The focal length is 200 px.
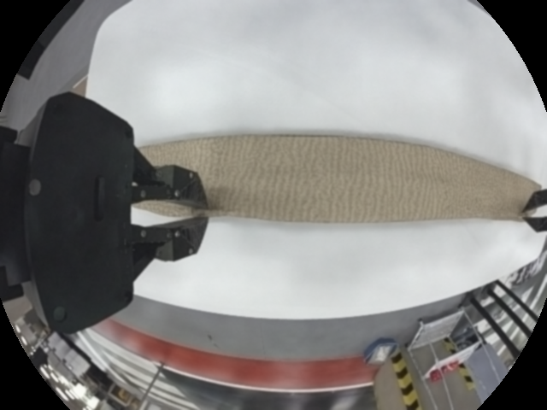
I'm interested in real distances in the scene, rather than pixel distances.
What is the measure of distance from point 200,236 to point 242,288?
0.448 feet

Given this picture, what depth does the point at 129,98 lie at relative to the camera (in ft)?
0.695

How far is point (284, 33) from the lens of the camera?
0.575 feet

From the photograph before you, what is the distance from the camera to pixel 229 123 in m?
0.211

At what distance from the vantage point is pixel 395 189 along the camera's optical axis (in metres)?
0.170

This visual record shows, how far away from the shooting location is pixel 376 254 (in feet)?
0.763

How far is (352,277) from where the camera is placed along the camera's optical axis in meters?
0.244

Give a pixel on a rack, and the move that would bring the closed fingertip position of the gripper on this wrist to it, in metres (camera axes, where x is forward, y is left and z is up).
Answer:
(424, 327), offset (0.931, -1.374, -1.049)

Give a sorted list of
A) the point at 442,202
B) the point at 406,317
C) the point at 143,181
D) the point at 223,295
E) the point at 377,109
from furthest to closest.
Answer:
the point at 406,317
the point at 223,295
the point at 377,109
the point at 442,202
the point at 143,181

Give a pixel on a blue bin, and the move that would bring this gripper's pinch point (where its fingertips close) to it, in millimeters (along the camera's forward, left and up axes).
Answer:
(373, 345), offset (1075, -949, -1218)

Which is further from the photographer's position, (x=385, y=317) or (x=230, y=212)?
(x=385, y=317)

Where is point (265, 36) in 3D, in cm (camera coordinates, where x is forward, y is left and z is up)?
(17.8, 1.0, 20.3)

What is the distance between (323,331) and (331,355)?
1.374ft

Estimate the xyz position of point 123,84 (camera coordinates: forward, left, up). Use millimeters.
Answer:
(206, 234, 188)

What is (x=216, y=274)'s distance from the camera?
0.868 feet

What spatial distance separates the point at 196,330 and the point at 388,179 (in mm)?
1912

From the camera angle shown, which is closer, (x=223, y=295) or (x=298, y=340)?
(x=223, y=295)

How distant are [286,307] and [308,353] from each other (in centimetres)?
164.1

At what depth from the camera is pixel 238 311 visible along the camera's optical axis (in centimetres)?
28.0
